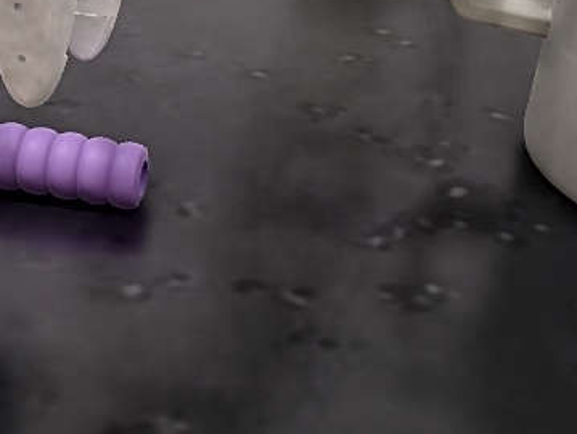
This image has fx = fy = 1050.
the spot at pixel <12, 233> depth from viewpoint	21 cm.
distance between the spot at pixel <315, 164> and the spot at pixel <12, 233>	7 cm.
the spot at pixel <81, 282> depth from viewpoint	20 cm.
